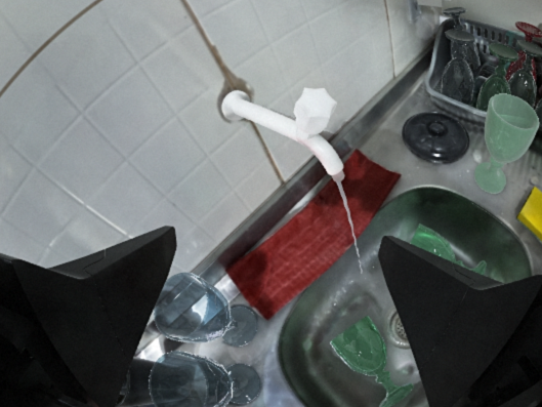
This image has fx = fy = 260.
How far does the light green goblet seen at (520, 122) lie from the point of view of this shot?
Around 10.0 inches.

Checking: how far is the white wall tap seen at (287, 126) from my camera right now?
Its depth is about 9.0 inches.

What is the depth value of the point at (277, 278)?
Estimated at 15.7 inches.

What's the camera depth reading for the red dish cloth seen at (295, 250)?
Roughly 16.4 inches.

